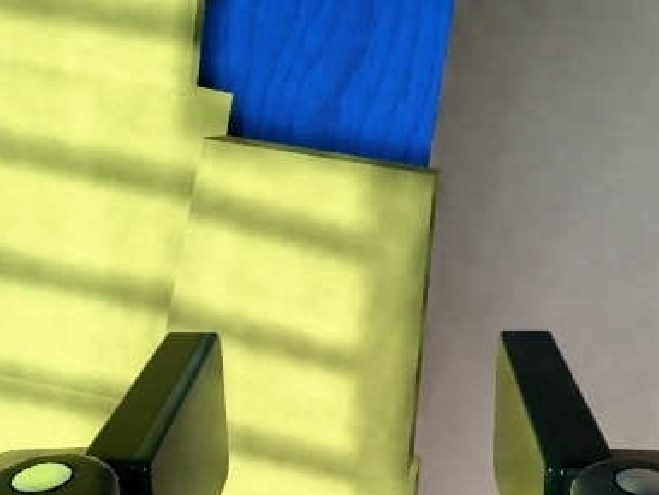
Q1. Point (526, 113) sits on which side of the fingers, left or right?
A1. From what I can see, right.

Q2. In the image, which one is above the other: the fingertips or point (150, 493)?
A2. The fingertips appear above point (150, 493) in the image.

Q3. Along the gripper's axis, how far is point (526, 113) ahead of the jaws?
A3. Looks like 17.6 centimetres.

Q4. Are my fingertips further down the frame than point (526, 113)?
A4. Yes.

